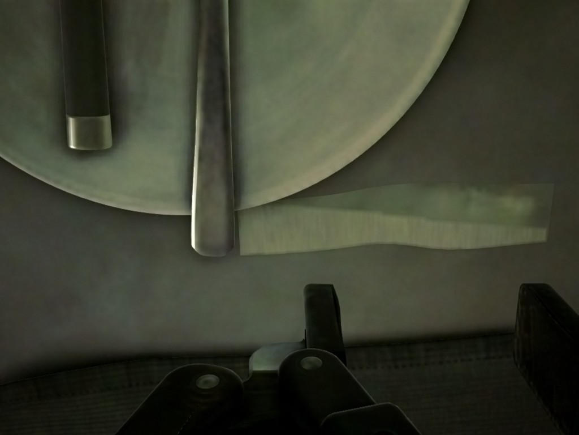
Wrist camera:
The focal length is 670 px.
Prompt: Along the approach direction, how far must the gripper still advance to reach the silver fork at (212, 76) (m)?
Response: 0.069 metres

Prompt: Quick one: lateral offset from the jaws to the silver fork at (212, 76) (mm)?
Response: Left: 58 millimetres

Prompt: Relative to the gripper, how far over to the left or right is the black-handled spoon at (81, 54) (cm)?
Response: Left: 10.0 centimetres

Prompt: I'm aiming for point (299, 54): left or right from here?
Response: Left

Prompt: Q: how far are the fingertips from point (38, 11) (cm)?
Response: 16.3 centimetres

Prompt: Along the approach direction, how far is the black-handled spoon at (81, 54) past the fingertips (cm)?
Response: 7.0 centimetres

